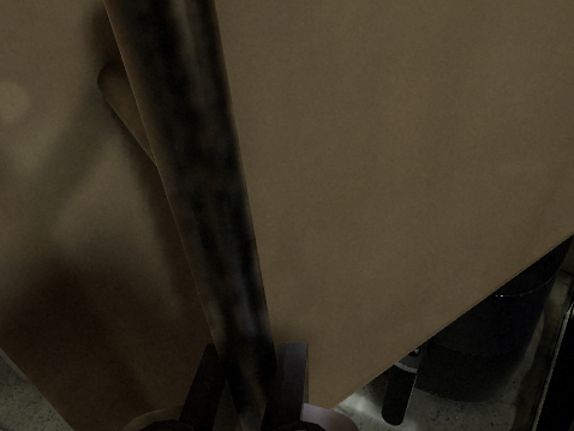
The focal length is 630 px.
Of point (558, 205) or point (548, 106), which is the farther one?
point (558, 205)

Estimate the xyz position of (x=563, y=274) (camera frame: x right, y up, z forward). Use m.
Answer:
(0.451, -0.096, 1.002)

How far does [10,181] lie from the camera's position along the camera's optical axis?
0.373 ft

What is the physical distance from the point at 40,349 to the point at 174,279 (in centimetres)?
3.4

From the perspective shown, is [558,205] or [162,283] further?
[558,205]

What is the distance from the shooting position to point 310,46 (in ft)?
0.44

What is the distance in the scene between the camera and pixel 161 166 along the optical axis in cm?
8.6

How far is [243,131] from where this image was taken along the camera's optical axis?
0.14 meters

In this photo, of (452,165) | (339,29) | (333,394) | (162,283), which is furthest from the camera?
(333,394)

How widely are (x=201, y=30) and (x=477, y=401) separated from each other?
0.88 m

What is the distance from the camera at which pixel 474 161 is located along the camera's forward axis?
0.21m

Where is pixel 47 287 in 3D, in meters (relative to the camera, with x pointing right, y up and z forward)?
(-0.050, -0.015, 0.136)

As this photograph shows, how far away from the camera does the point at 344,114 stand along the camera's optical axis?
15.5cm

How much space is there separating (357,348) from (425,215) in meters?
0.07

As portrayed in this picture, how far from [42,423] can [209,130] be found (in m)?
0.94

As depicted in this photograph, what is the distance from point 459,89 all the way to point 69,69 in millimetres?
113

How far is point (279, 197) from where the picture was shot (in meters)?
0.16

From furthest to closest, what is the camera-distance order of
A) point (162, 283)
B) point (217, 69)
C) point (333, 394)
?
1. point (333, 394)
2. point (162, 283)
3. point (217, 69)

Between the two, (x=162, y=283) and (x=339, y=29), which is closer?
(x=339, y=29)

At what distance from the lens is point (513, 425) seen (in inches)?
33.83

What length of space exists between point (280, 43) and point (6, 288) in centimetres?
7.4

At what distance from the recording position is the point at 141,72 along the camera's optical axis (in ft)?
0.24

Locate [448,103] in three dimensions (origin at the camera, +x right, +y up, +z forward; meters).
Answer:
(0.047, 0.033, 0.180)
